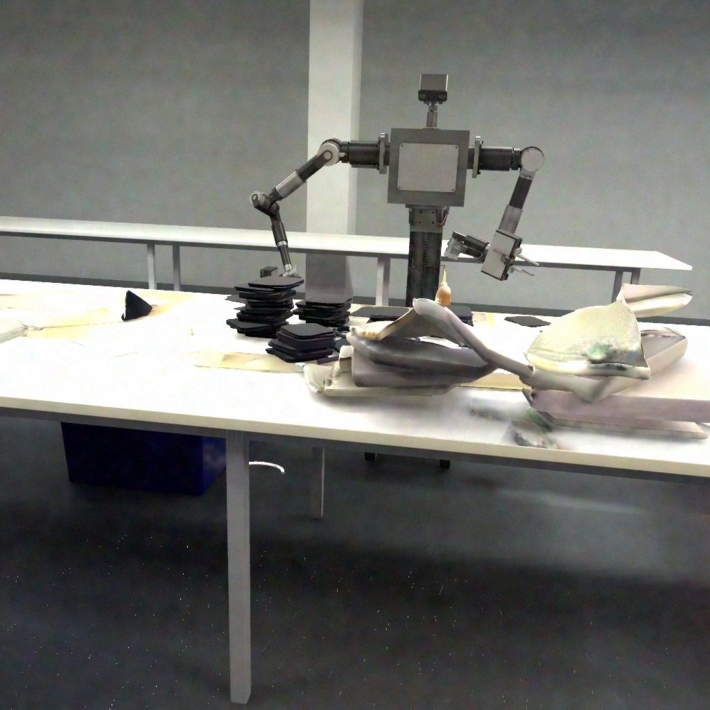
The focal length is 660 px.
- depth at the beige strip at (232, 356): 1.7 meters.
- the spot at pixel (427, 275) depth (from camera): 2.9 meters.
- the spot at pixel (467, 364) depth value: 1.2 meters.
